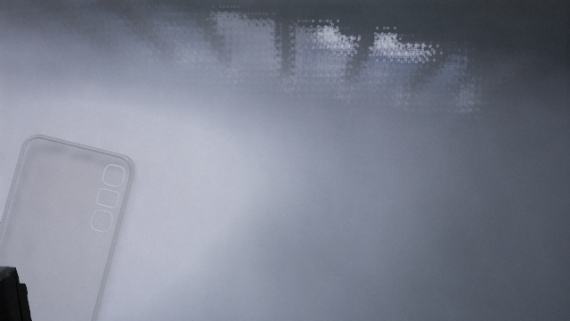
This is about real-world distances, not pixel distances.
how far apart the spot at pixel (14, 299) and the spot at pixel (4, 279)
0.006 m
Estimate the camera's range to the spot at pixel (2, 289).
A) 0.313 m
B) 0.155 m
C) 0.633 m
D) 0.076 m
D
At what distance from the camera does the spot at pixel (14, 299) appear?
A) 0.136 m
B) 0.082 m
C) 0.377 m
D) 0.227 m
B
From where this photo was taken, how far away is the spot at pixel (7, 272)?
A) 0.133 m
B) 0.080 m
B
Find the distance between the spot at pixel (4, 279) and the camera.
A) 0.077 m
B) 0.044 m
A
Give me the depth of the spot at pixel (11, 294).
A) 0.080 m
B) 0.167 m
A
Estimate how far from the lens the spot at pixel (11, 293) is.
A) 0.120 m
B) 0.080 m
B
